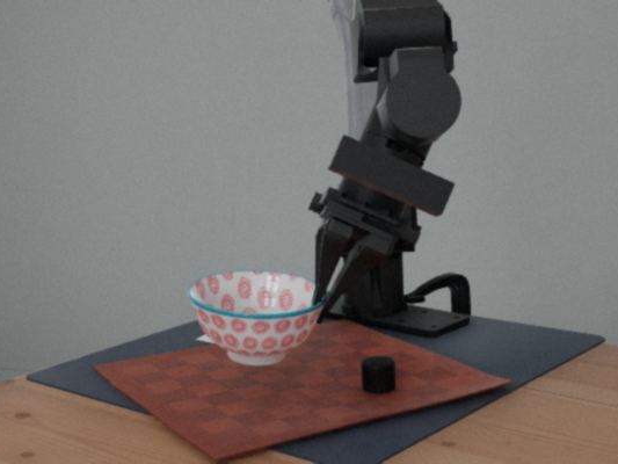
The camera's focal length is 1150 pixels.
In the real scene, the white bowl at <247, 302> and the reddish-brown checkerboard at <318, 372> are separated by 90 millimeters, point to point.
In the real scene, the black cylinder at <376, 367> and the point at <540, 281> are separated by 1835 millimeters, point to point.
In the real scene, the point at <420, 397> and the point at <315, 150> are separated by 1945 millimeters, point to point.
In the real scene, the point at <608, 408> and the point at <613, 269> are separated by 1802 millimeters, point to point.
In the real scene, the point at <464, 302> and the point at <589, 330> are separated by 1564 millimeters, point to point.
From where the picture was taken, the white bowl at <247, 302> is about 1027 millimeters away.
